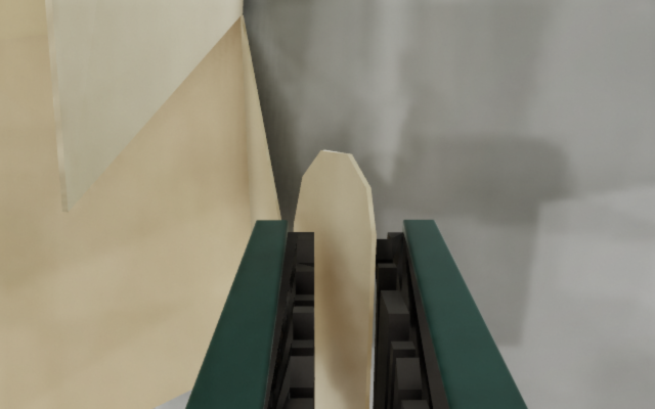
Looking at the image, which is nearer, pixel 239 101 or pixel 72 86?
pixel 72 86

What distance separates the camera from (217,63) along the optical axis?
4.82 inches

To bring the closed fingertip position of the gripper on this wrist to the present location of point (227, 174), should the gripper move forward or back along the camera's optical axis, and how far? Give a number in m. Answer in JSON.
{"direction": "forward", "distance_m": 0.046}

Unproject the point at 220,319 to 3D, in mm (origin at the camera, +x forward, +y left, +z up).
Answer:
(62, 10, -11)

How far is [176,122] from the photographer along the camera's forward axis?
0.121 meters

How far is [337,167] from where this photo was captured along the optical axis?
74 millimetres

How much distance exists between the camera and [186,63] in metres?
0.088

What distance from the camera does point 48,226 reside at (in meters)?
0.111

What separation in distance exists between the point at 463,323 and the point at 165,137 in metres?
0.077

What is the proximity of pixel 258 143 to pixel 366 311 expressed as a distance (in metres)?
0.058

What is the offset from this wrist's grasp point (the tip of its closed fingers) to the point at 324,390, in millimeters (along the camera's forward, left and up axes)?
(7, 3, -13)

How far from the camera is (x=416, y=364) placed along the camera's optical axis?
56mm

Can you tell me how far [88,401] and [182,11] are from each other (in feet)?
0.272

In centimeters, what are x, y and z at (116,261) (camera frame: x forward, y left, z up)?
(12.2, 4.0, -1.1)

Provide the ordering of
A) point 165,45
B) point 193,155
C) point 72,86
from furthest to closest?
point 193,155 → point 165,45 → point 72,86

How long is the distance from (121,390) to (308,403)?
0.093m

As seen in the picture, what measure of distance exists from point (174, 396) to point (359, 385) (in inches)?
3.11

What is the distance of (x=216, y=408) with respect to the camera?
50 millimetres

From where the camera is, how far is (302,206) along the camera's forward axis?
9.3cm

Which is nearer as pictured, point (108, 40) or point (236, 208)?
point (108, 40)

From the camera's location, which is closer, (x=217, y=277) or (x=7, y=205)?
(x=7, y=205)

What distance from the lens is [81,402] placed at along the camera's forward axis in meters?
0.127

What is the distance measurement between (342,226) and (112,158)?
0.026m

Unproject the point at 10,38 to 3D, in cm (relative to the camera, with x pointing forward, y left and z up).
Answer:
(9.8, 4.8, 2.5)

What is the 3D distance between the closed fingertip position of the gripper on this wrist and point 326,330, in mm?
5

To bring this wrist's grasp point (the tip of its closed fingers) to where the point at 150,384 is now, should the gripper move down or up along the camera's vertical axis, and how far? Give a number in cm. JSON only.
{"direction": "down", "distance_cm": 2.5}

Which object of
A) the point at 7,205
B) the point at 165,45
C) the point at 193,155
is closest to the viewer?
the point at 165,45
